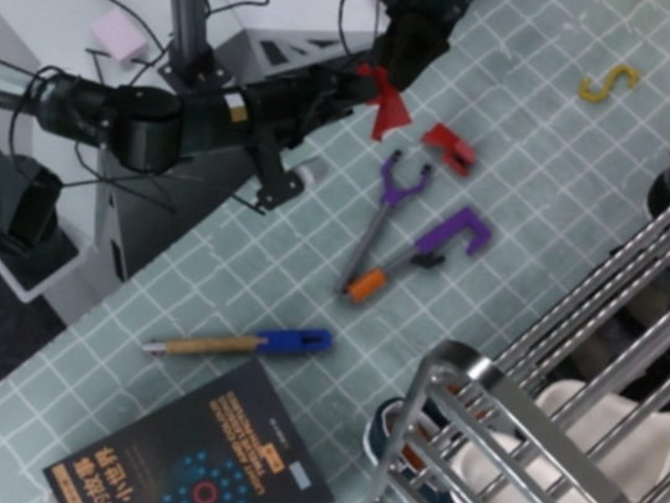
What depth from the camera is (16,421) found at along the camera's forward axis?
1593mm

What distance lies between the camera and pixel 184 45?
1.68 metres

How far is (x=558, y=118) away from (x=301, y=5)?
0.38 meters

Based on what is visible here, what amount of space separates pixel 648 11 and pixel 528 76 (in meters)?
0.19

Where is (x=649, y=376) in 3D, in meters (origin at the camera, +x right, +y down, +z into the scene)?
(0.323, 0.129, 1.485)

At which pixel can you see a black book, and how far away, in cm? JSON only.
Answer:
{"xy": [216, 486], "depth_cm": 148.1}

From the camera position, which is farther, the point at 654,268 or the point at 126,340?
the point at 126,340

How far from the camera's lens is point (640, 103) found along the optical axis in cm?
179.6

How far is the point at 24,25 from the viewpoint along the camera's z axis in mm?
1890

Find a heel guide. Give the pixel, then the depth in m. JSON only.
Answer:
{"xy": [391, 101], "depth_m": 1.354}

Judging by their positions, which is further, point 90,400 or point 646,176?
point 646,176

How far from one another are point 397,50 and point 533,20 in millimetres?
518

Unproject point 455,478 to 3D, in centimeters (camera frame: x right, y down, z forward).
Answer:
(10.3, 19.5, 122.8)

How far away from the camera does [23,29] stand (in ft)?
6.20

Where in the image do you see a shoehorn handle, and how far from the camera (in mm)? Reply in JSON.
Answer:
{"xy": [292, 344], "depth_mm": 1632}

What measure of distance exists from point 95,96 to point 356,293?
1.749ft

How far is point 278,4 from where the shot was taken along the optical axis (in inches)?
74.46

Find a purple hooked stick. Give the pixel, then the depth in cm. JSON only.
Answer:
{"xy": [451, 229], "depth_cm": 169.9}

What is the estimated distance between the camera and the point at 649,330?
44.99 inches

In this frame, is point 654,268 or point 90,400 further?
point 90,400

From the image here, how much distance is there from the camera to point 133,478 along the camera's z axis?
1471mm
